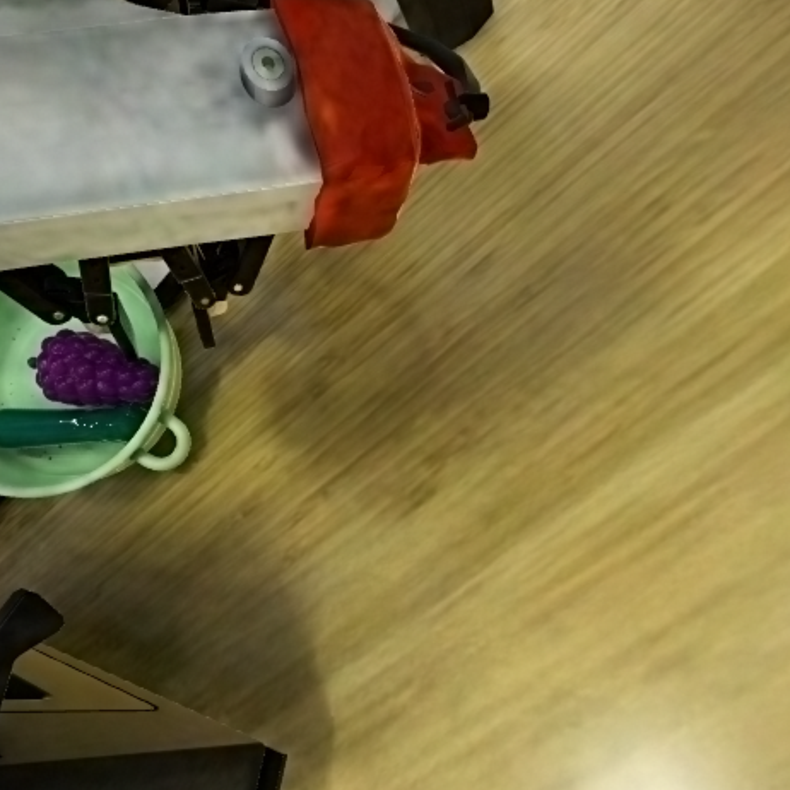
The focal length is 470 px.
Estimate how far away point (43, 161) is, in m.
0.093
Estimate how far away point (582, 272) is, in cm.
20.2
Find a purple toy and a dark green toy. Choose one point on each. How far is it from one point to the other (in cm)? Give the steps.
Purple toy: at (89, 377), depth ≈ 27.8 cm
Dark green toy: at (2, 435), depth ≈ 29.0 cm
Difference in the image plane ≈ 6.9 cm
Depth difference = 29.0 - 27.8 = 1.2 cm
Total distance = sqrt(difference in the image plane^2 + depth difference^2) = sqrt(6.9^2 + 1.2^2) = 7.0 cm
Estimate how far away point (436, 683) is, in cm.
16.5
